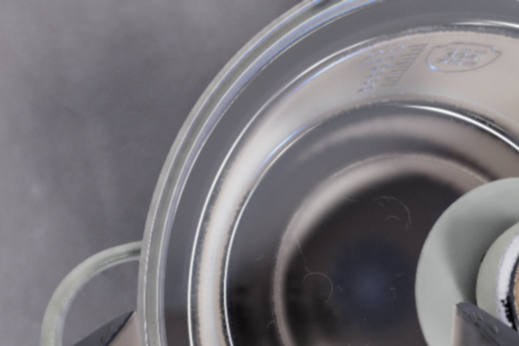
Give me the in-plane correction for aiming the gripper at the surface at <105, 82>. left 11 cm and up 1 cm
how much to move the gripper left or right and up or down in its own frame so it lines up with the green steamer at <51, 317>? left 8 cm and down 4 cm
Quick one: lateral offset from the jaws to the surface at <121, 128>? left 10 cm
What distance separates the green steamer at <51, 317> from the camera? roughly 21 cm
